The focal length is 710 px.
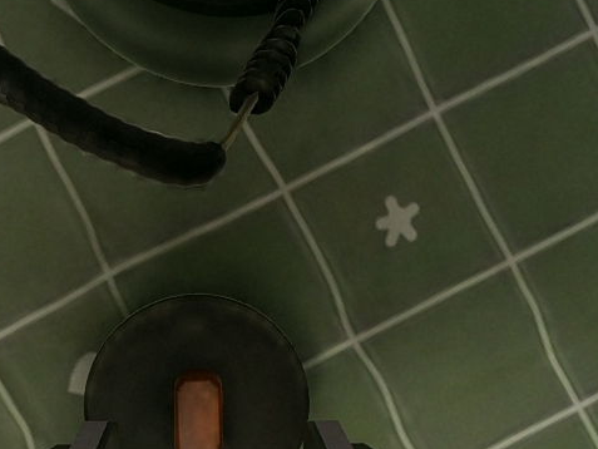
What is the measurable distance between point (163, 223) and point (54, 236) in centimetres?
3.0

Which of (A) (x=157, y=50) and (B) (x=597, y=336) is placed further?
(B) (x=597, y=336)

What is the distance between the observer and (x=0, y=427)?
19.1cm

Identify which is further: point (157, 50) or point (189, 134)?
point (189, 134)

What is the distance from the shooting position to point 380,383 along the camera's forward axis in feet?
0.68

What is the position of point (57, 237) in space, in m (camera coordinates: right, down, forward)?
(-0.066, 0.004, 0.190)

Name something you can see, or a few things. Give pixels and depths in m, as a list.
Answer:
- dark green pot (167, 6): 0.133 m

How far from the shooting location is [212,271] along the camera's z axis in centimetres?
19.6

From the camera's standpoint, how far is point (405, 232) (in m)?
0.20

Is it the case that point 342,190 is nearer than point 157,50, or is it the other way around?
point 157,50

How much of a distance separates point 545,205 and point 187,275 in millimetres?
103

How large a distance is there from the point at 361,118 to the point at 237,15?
0.236ft

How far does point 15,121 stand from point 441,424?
0.480 feet

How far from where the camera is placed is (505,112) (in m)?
0.20

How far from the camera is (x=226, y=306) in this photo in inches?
7.19

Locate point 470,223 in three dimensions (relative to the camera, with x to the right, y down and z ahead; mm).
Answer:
(48, 0, 206)

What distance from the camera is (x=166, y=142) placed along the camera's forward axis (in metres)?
0.11

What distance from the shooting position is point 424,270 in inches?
8.08
